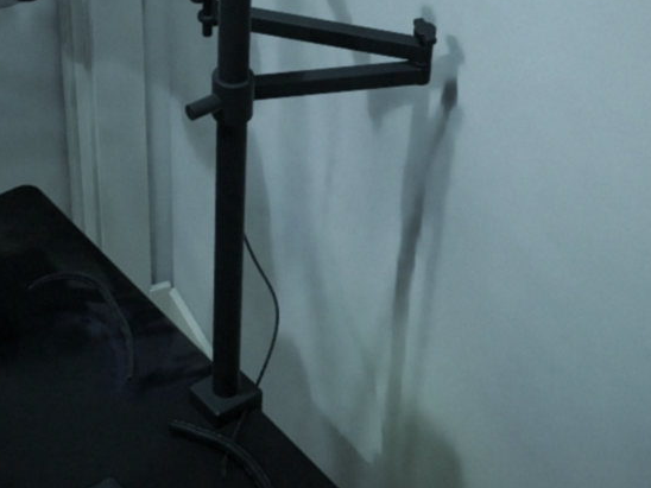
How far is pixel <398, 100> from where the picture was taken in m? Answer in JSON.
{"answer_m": 2.1}

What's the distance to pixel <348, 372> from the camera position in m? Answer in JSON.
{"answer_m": 2.5}

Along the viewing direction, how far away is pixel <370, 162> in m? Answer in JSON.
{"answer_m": 2.3}

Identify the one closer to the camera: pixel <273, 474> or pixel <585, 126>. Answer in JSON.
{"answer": "pixel <585, 126>"}

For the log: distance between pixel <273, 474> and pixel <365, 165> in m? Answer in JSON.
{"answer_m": 0.4}

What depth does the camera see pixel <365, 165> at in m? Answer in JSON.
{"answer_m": 2.3}

